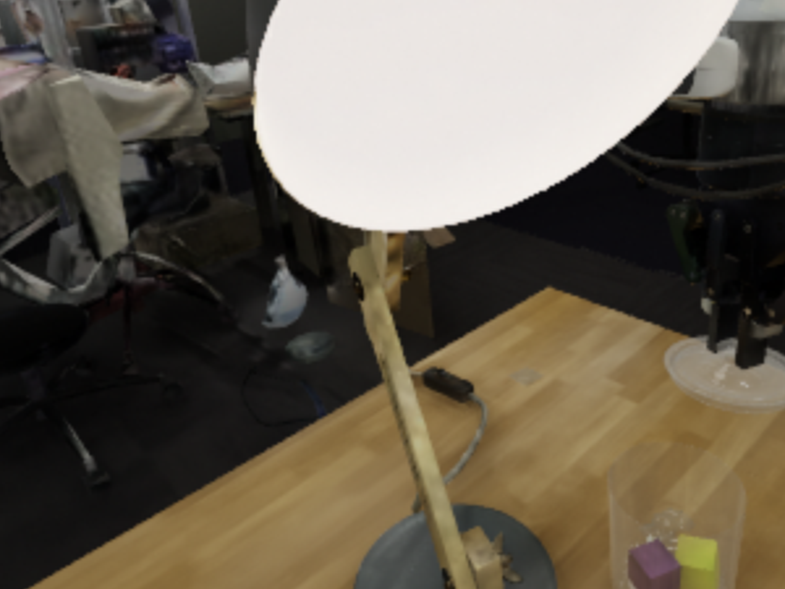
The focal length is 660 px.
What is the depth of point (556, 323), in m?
0.835
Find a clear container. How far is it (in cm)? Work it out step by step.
Location: (655, 571)
Edges: (610, 541), (740, 541)
Size in pixels = 740 - 610 = 130 px
Actual size: about 8.1 cm
Distance = focal length * actual size / size in pixels = 660 * 8.1 / 130 = 41.1 cm
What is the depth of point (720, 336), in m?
0.471
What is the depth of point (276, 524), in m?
0.563
